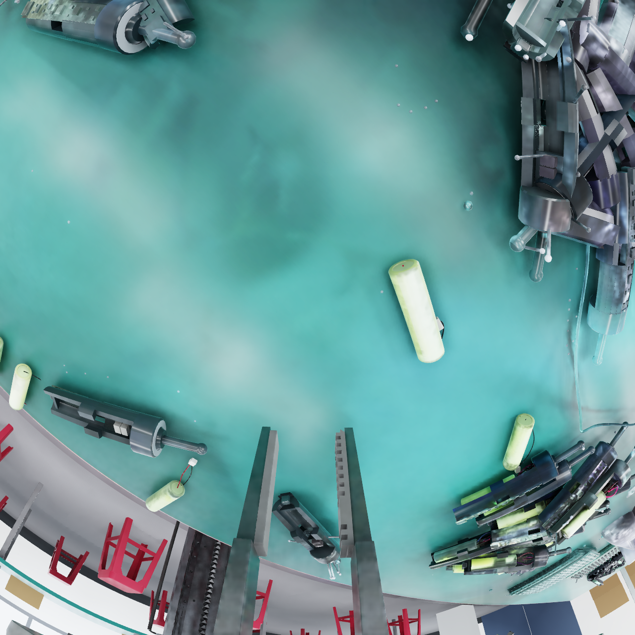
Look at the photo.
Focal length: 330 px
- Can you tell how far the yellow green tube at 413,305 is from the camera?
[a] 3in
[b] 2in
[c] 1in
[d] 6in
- d
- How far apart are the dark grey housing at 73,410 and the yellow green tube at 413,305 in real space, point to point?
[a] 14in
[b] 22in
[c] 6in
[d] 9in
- d
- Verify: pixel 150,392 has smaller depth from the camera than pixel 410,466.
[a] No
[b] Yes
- b
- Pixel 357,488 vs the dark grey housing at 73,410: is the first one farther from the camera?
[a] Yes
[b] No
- b
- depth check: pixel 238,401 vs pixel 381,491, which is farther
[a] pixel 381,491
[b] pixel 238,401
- a
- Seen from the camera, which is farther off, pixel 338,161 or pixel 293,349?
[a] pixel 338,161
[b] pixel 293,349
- b
